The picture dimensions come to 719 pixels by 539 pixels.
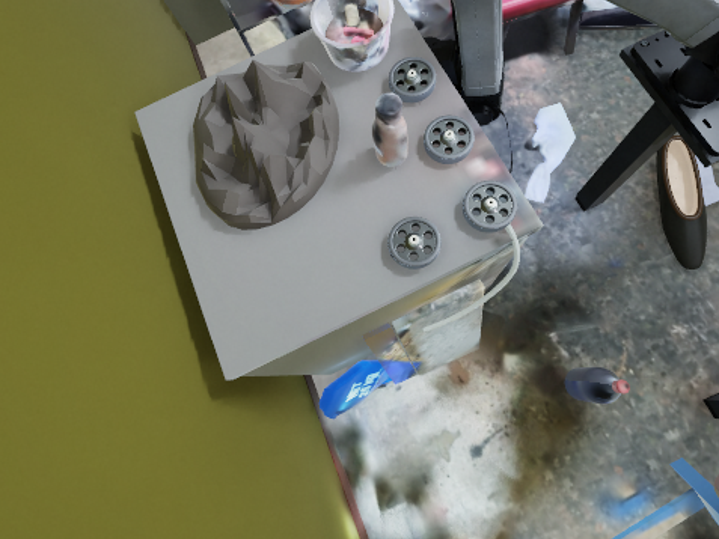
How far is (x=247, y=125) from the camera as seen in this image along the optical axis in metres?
0.407

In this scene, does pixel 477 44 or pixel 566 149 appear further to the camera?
pixel 566 149

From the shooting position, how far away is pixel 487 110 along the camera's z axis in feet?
1.962

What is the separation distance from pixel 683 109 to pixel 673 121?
19mm

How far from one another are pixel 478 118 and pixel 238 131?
38.2 centimetres

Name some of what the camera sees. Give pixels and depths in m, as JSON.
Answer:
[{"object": "dark flat shoe", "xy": [679, 185], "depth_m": 0.852}, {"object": "capped container", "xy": [391, 133], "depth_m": 0.389}, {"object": "grey wheel", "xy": [489, 207], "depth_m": 0.400}, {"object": "white round container", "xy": [348, 56], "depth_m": 0.456}]

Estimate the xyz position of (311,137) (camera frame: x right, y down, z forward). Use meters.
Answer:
(-0.054, -0.147, 0.450)

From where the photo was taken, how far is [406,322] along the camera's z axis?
0.567 m

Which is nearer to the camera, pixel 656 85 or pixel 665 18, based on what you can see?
pixel 665 18

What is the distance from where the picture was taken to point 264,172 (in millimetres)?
417

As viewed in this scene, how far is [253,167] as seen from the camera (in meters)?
0.424

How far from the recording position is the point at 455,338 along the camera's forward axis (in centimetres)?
71.6

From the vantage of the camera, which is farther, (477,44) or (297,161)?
(477,44)

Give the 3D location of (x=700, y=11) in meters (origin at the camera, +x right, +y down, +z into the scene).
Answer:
(0.357, -0.270, 0.401)

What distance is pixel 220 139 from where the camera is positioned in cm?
44.7

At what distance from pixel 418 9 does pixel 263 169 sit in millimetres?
810

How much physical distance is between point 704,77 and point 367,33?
0.425 m

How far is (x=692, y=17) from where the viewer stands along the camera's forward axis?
16.05 inches
